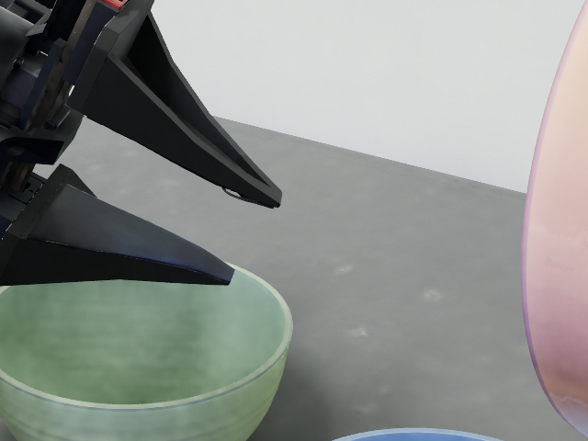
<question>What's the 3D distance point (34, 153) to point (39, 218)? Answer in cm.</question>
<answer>2.7 centimetres</answer>
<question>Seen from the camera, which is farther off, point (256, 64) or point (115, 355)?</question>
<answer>Point (256, 64)</answer>
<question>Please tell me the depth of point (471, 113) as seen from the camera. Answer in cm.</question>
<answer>88.1 centimetres</answer>
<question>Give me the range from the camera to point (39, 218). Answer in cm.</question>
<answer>38.4 centimetres</answer>
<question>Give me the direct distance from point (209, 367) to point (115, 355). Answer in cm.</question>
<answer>5.1 centimetres</answer>
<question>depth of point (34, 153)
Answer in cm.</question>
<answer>36.7 centimetres</answer>
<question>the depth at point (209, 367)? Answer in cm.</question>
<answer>58.7 centimetres</answer>
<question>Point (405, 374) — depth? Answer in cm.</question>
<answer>62.7 centimetres</answer>
